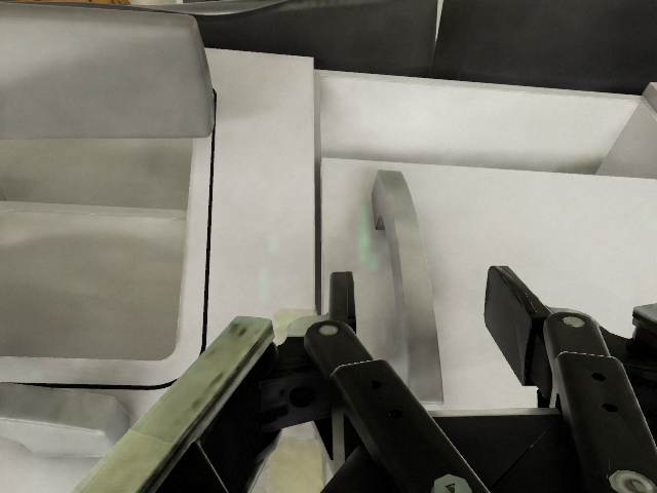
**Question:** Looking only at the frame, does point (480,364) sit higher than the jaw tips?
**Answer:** No.

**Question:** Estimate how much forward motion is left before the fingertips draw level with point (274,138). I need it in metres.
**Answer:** 0.13 metres.

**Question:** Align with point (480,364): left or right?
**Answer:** Right.

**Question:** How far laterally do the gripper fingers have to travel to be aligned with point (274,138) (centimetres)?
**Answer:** Left: 6 centimetres.

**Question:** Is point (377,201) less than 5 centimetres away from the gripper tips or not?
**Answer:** No.

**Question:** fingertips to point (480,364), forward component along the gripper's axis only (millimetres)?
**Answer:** 15 millimetres.

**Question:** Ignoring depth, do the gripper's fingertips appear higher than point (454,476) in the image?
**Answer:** Yes.

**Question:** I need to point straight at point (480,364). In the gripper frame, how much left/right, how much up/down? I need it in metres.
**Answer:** Right: 0.03 metres; down: 0.04 metres.

